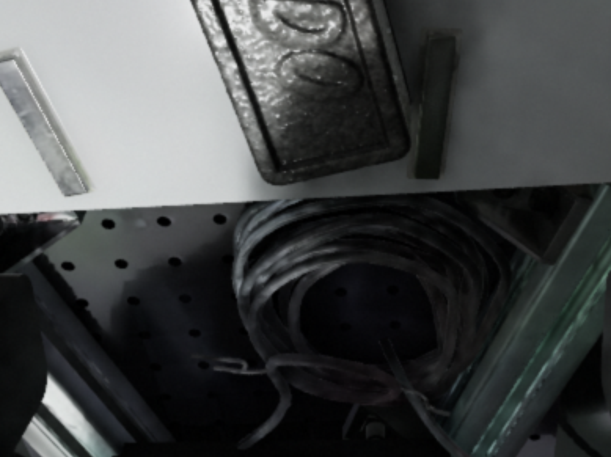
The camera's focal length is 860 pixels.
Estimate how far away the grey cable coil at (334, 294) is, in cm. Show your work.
True span ~ 12.5 cm
Edge pixels: (234, 260), (483, 344)
Apparent span = sqrt((483 - 234)**2 + (344 - 260)**2) = 263 px
Depth = focal length * true span / apparent span = 860 * 12.5 / 263 = 40.9 cm
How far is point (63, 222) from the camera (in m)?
0.373
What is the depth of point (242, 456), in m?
0.430
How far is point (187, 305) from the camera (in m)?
0.422
